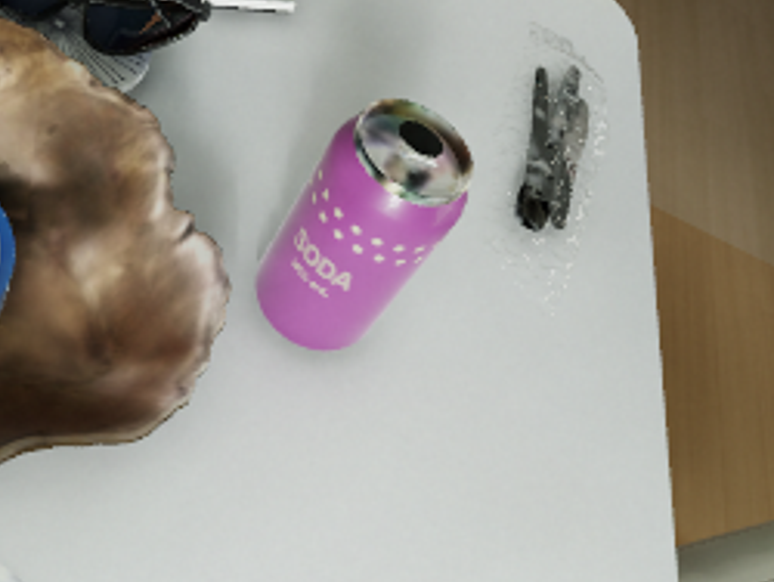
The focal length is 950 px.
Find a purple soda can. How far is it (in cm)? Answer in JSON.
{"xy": [385, 196], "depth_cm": 38.5}
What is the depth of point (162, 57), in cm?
55.0
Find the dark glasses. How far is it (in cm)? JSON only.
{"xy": [140, 32], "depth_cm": 52.6}
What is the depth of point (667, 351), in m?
1.716
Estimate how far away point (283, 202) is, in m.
0.524
